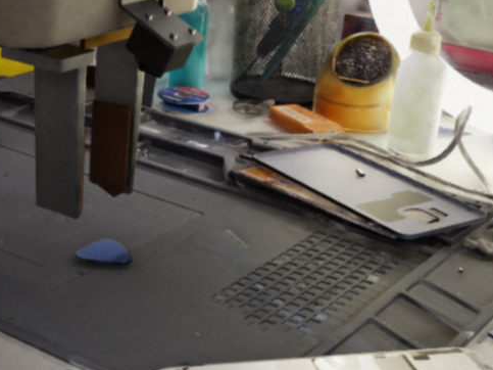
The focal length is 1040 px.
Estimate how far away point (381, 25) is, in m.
0.830
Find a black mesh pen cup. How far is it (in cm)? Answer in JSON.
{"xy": [294, 96], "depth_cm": 86.8}
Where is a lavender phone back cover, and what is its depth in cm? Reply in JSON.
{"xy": [393, 188], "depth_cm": 64.7}
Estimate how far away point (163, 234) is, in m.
0.595
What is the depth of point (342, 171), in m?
0.670
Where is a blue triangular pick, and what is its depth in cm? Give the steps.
Position in the image: (119, 253)
Opposite edges: (81, 248), (130, 253)
Apparent span = √((130 − 81)² + (253 − 248)²) = 49 px
Physical span ≈ 2.7 cm
Distance = focal length × physical span / apparent span = 1040 × 2.7 / 49 = 57.3 cm
